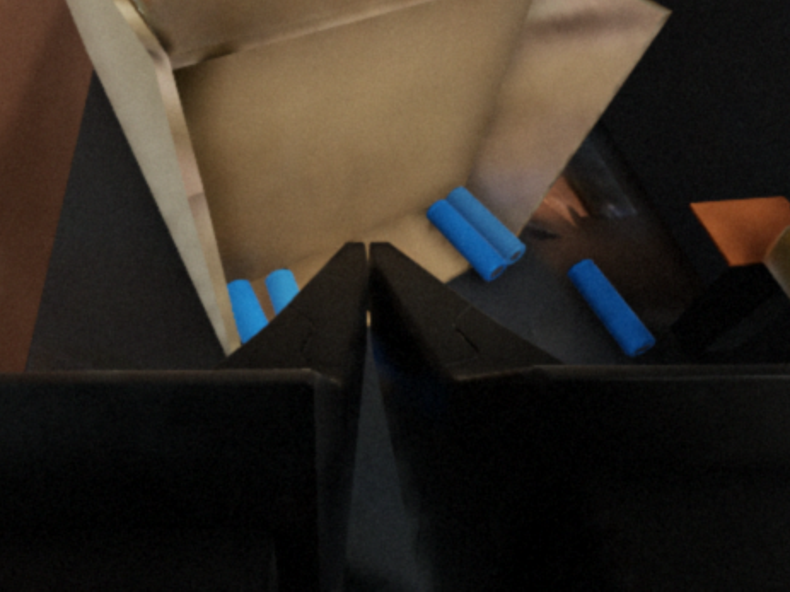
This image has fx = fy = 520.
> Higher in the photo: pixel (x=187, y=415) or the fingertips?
the fingertips
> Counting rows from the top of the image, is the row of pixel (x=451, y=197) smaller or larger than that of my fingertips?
smaller
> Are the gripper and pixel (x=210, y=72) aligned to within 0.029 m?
no
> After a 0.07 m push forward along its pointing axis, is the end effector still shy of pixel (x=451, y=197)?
yes
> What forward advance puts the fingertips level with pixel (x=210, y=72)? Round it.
0.07 m
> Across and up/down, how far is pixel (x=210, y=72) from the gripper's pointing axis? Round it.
0.04 m left / 0.03 m up
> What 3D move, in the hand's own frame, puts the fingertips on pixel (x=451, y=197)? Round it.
0.06 m right / 0.05 m down / 0.17 m forward
